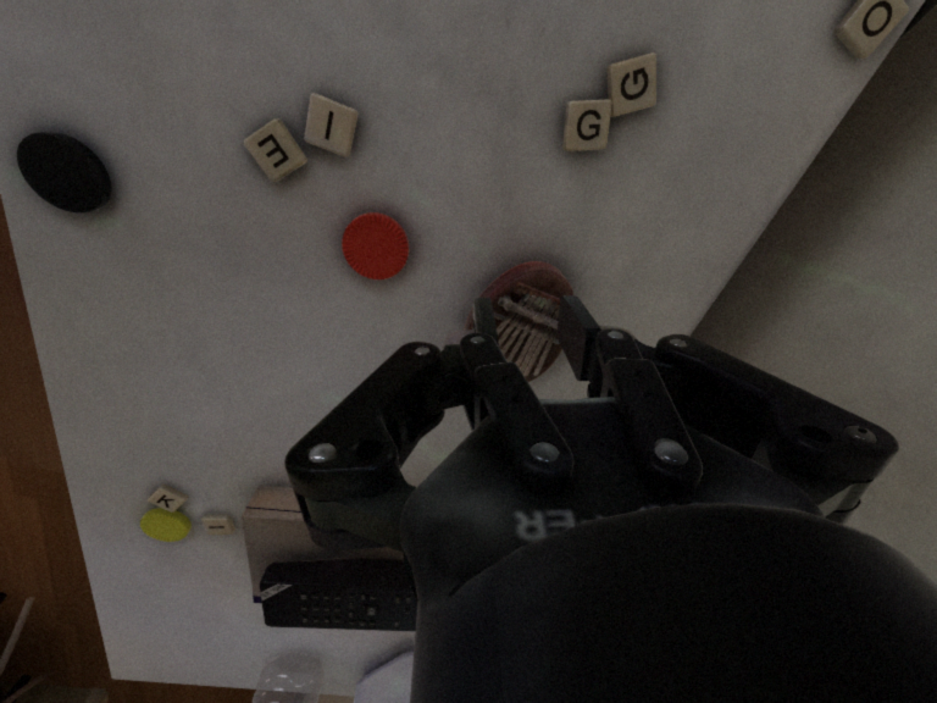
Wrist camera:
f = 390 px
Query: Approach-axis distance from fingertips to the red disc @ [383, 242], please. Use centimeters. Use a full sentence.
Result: Counting only the direction the gripper points, the red disc @ [383, 242] is ahead of the jaw tips by 4 centimeters.
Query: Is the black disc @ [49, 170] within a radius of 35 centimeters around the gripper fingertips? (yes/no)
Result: Yes
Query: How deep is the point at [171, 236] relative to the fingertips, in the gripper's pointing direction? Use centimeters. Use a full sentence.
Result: The forward offset of the point at [171, 236] from the gripper's fingertips along the gripper's pointing direction is 4 centimeters.
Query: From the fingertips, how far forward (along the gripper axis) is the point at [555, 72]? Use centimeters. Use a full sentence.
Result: Measured along the approach axis, the fingertips are short of the point at [555, 72] by 4 centimeters.
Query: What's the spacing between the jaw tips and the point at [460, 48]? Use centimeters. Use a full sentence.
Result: Distance from the claw tips to the point at [460, 48] is estimated at 11 centimeters.
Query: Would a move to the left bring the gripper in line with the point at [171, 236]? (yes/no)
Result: Yes
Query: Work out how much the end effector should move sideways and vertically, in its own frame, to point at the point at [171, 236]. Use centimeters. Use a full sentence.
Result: Aligning the claw with the point at [171, 236] in the gripper's own frame takes 17 centimeters left and 3 centimeters up.
